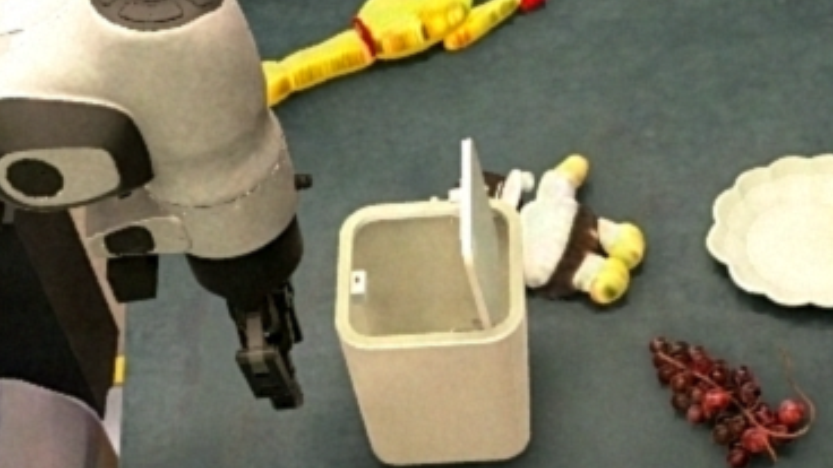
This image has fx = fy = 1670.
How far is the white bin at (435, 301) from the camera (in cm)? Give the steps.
Actual size ~ 20.6 cm
Edges: (425, 201), (438, 463)
Apparent size = sqrt((438 - 425)**2 + (463 - 201)**2) = 262 px
Depth = focal length * actual size / apparent size = 1670 * 20.6 / 262 = 131.3 cm
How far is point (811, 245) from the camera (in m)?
1.414
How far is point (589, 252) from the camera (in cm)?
139.7
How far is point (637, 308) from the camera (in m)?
1.403
